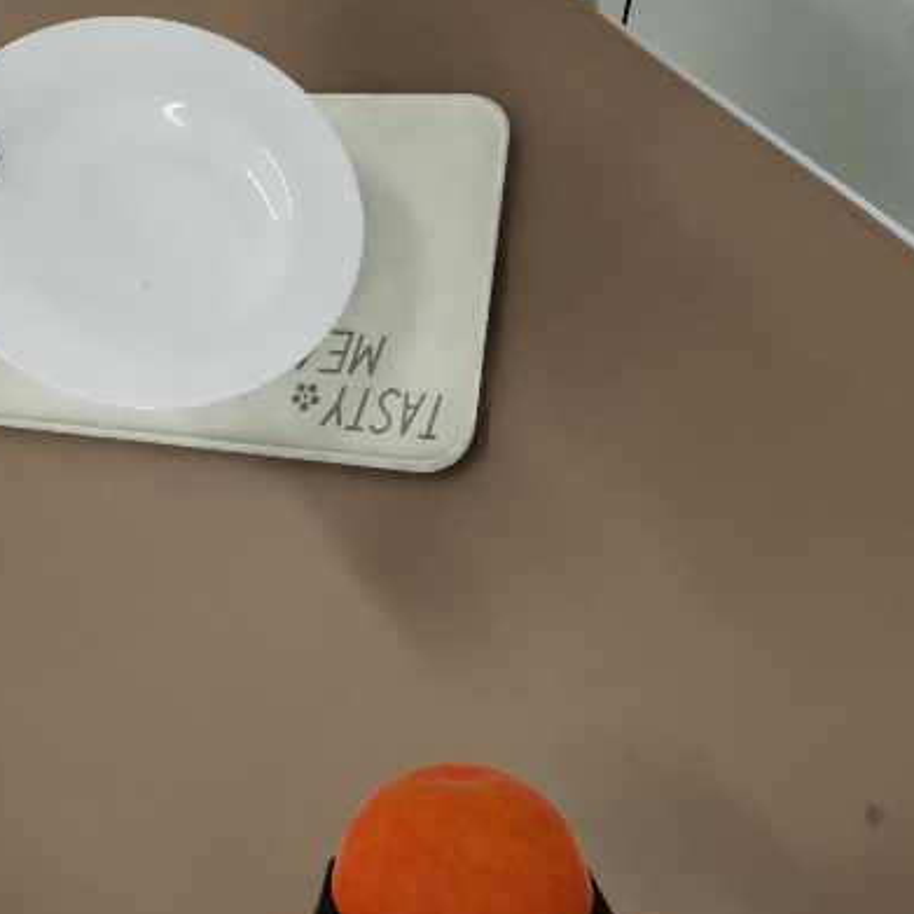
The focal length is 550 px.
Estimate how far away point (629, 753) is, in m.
0.304
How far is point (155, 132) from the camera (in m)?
0.326
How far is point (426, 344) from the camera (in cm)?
36.4
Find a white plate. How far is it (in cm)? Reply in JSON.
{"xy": [143, 241], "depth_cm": 31.9}
